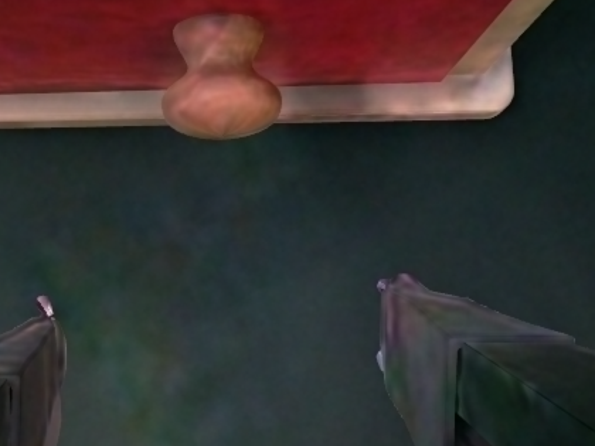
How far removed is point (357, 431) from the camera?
0.264m

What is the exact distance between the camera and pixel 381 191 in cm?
27.3

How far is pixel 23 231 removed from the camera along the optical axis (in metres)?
0.262

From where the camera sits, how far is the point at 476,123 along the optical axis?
279mm

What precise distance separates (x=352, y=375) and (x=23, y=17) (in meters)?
0.116

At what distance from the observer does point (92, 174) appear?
266 mm

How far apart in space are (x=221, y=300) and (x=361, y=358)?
36mm

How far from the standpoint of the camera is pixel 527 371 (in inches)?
4.39

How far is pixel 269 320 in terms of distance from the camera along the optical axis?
0.871 ft

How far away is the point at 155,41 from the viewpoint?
0.737 ft

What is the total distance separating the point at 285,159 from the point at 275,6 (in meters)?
0.069

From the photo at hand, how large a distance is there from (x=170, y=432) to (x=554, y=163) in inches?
4.52

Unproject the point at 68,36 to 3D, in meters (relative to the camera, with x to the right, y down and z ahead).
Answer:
(-0.046, -0.037, 0.218)

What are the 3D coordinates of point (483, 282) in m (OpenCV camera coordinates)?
(0.045, 0.014, 0.273)

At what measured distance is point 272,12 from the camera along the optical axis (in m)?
0.211

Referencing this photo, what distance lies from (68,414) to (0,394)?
14.6cm

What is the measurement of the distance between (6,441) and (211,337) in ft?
0.477

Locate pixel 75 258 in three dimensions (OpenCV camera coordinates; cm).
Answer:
(-5.3, 0.8, 26.2)
